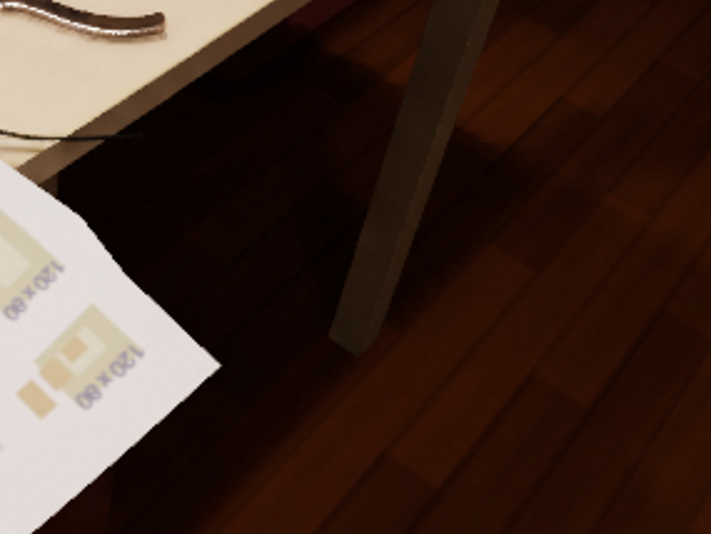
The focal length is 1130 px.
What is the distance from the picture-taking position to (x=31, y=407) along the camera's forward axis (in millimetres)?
355

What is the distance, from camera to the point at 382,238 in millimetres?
1246

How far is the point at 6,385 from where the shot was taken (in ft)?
1.18

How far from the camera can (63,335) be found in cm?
37.7

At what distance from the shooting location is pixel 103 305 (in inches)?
15.33

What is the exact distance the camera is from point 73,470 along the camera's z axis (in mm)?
344

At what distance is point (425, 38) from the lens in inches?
42.03

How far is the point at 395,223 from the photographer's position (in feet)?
4.01

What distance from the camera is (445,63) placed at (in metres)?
1.07
